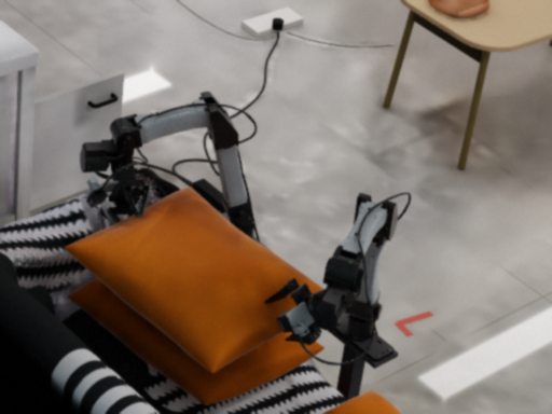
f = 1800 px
Prompt: Range to the table at (530,29)?
a. 11.00 metres
b. 5.74 metres
c. 21.08 metres
d. 40.41 metres
Response: b

Prompt: Using depth, how far is the spot at (164,215) from the table at (530,29)?
a. 1.82 metres
b. 0.36 metres
c. 0.62 metres
d. 1.06 metres
Response: a

Prompt: Work out how far the spot at (82,349) is from the camera's viewpoint.
a. 13.04 metres
b. 7.19 metres
c. 3.97 metres
d. 23.64 metres
Response: c

Prompt: If I drew a straight line from the spot at (268,204) to the spot at (82,349), how long would it be?
a. 1.76 metres
b. 3.50 metres
c. 0.44 metres
d. 0.88 metres
Response: a

Prompt: What depth would a depth sensor at the camera report for the spot at (164,215)?
a. 4.39 metres
b. 2.01 metres
c. 20.96 metres
d. 9.60 metres
Response: a

Prompt: What's the camera's distance to the spot at (268,204)?
a. 11.12 metres
b. 5.65 metres
Response: b

Prompt: I need to know if the spot at (115,84) is closer than 10 metres to the camera.
a. Yes
b. No
Response: a

